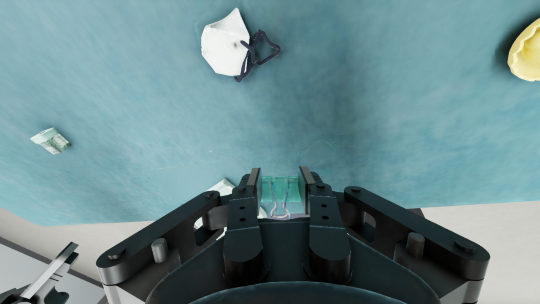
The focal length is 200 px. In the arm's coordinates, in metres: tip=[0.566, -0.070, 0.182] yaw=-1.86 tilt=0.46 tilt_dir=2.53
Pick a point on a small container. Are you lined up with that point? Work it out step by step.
Small container: pixel (54, 143)
Where the gripper would land: (289, 124)
Error right in the picture ~ -0.336 m
Error up in the picture ~ -0.036 m
Picture right, in the arm's axes = (cos(yaw), sin(yaw)) = (cos(-1.86), sin(-1.86)) = (-0.285, -0.958)
Picture up, in the arm's axes = (-sin(yaw), cos(yaw)) = (0.958, -0.285)
Move = error right * picture right + error up * picture up = -0.336 * (-0.285, -0.958) + (-0.036) * (0.958, -0.285) = (0.061, 0.332) m
New position = tip + move = (0.566, -0.070) + (0.061, 0.332) = (0.627, 0.262) m
Distance to move = sqrt(0.061**2 + 0.332**2) = 0.338 m
Lined up (within 0.02 m)? 0.338 >= 0.02, so no
